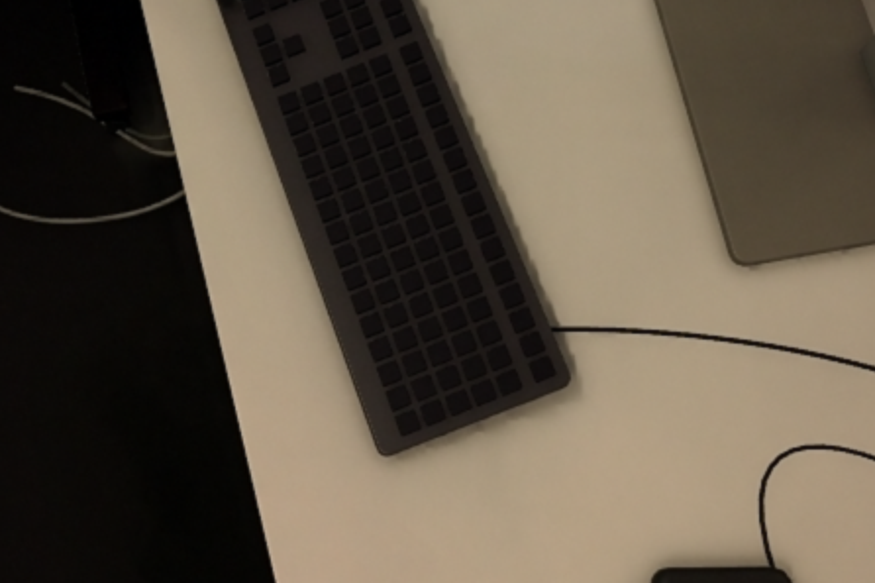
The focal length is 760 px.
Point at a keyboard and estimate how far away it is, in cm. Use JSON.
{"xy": [344, 87], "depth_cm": 57.7}
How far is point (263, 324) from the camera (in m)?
0.558
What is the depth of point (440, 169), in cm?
56.2
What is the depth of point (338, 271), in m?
0.554
